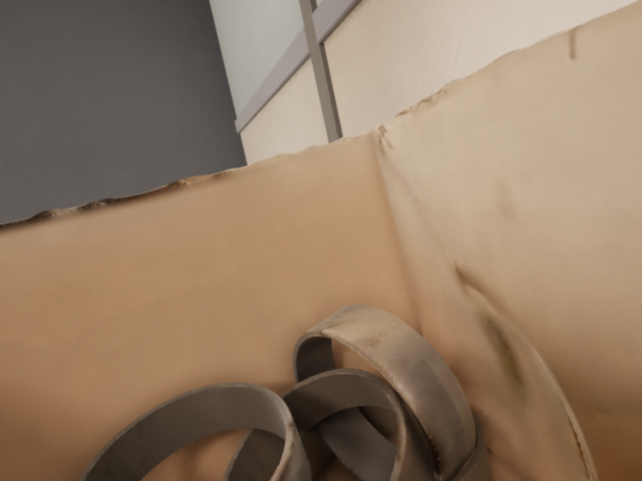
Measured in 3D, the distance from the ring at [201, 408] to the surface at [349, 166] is 0.14 m.
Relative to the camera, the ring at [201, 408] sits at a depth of 0.20 m.
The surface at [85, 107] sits 1.93 m from the camera.
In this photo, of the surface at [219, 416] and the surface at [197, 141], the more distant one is the surface at [197, 141].
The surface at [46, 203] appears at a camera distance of 1.92 m.
